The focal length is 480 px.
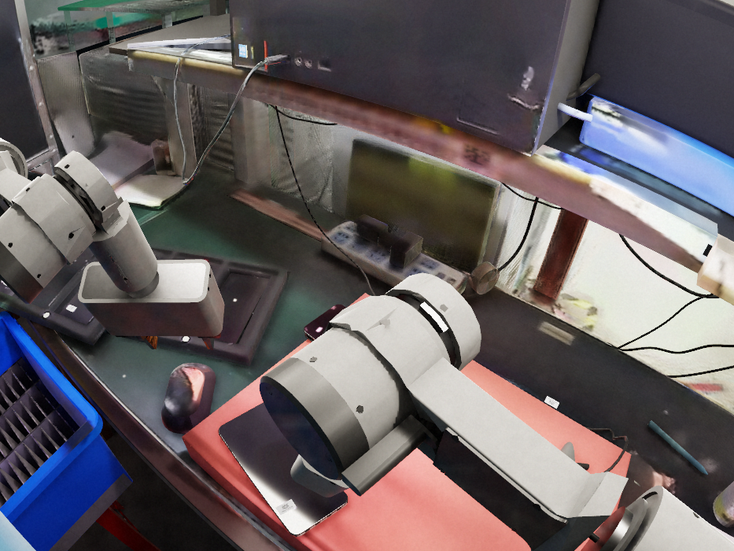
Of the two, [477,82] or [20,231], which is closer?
[20,231]

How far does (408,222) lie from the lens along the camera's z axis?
1.295 meters

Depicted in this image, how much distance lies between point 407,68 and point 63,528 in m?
0.870

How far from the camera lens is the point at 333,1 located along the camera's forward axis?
422 millimetres

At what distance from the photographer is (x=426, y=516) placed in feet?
1.635

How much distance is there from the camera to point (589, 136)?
1.488ft

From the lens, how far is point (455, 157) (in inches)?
18.19

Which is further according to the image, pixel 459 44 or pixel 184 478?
pixel 184 478

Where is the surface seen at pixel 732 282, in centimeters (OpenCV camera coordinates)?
(30.8, 0.0, 32.6)

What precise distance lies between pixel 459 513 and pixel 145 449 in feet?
1.409

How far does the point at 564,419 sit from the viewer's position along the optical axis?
611 millimetres

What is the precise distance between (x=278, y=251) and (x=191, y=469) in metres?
0.478

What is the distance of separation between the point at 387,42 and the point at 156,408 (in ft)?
1.875

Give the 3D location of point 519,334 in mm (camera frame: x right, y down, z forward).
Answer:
(267, 100, 809)

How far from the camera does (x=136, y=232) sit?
0.362m

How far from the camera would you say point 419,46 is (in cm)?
40.0

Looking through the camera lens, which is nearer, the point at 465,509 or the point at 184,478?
the point at 465,509
